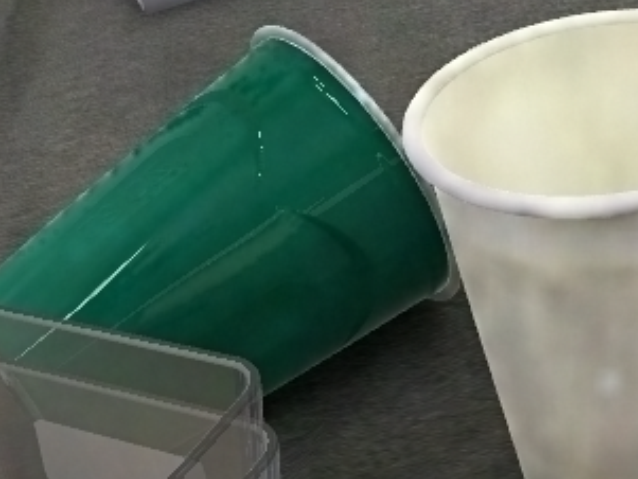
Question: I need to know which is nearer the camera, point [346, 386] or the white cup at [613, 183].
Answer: the white cup at [613, 183]

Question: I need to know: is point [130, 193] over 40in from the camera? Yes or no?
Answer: no

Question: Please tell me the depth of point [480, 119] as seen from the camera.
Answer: approximately 16.1in

